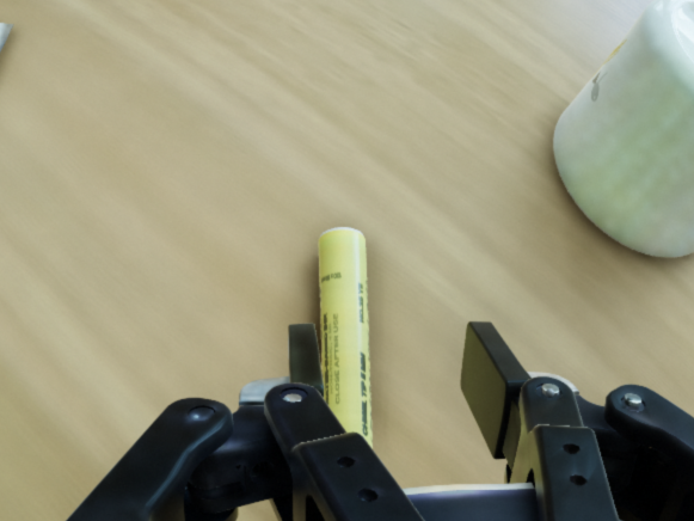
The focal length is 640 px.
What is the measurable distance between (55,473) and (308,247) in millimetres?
132

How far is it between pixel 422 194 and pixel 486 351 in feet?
0.421

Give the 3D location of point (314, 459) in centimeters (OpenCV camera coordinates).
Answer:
(-0.5, 3.2, 9.9)

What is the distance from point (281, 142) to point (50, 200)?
0.104 meters

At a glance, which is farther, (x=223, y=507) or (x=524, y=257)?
(x=524, y=257)

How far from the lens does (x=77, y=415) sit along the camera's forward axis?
0.215m

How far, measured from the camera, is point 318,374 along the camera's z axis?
14.1 cm

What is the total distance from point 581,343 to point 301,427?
0.171 metres

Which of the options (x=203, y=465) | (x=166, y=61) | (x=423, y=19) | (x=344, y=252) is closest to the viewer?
(x=203, y=465)

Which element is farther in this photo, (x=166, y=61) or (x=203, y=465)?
(x=166, y=61)

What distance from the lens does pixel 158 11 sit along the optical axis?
0.313m

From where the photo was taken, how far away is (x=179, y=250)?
0.820 ft

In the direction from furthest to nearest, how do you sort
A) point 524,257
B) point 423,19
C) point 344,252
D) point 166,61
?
point 423,19 > point 166,61 > point 524,257 > point 344,252

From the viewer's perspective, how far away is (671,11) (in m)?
0.220

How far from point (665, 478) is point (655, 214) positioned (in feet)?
0.515

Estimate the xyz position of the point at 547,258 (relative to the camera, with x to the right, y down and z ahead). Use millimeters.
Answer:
(86, -2, 266)

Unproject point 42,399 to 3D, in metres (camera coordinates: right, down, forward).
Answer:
(-0.115, 0.051, 0.216)

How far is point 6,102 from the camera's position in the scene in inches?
10.96

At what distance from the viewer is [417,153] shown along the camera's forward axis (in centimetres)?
28.3

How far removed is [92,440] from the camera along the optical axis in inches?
8.34

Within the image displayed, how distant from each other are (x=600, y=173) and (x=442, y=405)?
121 mm

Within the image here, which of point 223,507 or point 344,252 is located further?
point 344,252

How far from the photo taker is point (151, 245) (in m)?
0.250
